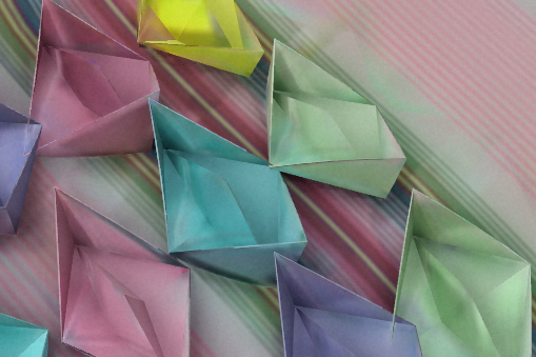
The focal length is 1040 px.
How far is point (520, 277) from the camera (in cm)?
32.3
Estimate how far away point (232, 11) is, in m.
0.364
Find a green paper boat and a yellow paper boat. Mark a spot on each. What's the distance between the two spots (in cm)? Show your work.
Green paper boat: pixel (460, 293), depth: about 30.5 cm
Yellow paper boat: pixel (171, 24), depth: about 35.6 cm
Difference across the image: about 13.1 cm
Depth difference = 35.6 - 30.5 = 5.1 cm
Total distance = sqrt(difference across the image^2 + depth difference^2) = sqrt(13.1^2 + 5.1^2) = 14.1 cm
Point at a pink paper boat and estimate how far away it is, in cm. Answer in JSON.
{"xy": [70, 96], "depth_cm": 34.1}
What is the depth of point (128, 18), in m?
0.359
